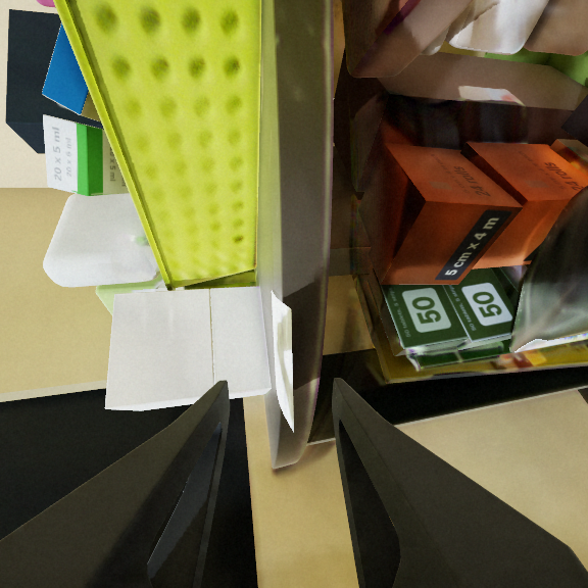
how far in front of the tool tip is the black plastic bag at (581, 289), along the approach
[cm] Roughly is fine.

About 9 cm.

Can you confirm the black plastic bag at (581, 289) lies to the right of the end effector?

Yes.

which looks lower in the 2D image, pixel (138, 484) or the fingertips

Pixel (138, 484).

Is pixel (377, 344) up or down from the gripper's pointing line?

Down.

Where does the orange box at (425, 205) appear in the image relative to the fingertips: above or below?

Above.

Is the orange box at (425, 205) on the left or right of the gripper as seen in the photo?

Right.

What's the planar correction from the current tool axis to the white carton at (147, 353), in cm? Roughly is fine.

Left by 9 cm and down by 4 cm.

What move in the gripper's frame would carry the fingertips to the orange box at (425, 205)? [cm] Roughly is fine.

Right by 10 cm, up by 5 cm and forward by 11 cm.

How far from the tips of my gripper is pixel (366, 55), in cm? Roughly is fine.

About 21 cm.

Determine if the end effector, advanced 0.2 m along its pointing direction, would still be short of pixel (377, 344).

No.

